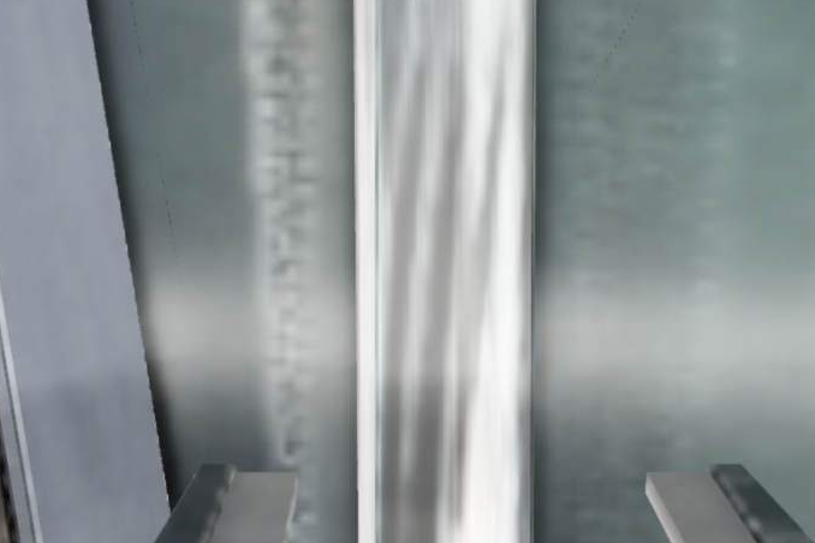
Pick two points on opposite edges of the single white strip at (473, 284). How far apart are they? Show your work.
Real size ≈ 2.7 cm
Endpoints: (375, 284), (534, 284)
Size in pixels = 534 - 375 = 159 px
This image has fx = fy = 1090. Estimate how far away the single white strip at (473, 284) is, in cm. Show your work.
Depth = focal length · real size / size in pixels = 1090 · 2.7 / 159 = 18.5 cm
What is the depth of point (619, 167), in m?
0.196
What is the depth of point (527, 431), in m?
0.183
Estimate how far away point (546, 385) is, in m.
0.198
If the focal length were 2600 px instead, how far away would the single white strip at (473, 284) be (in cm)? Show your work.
Depth = focal length · real size / size in pixels = 2600 · 2.7 / 159 = 44.2 cm
